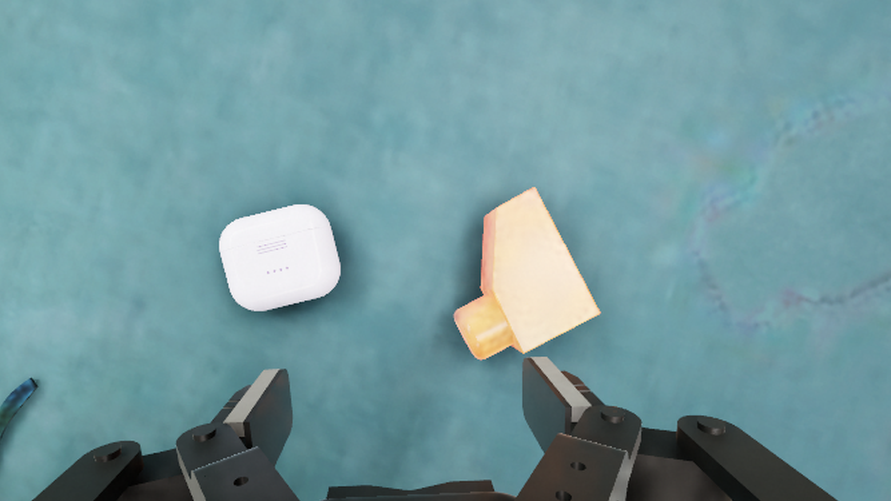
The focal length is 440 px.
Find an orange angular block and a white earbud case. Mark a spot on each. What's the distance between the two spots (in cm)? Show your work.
Orange angular block: at (518, 266), depth: about 19.1 cm
White earbud case: at (279, 238), depth: about 20.1 cm
Offset in the image plane: about 10.8 cm
Depth offset = 20.1 - 19.1 = 1.0 cm
Total distance = sqrt(offset in the image plane^2 + depth offset^2) = sqrt(10.8^2 + 1.0^2) = 10.8 cm
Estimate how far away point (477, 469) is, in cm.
22.5
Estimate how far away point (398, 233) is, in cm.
22.3
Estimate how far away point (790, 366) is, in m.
0.220
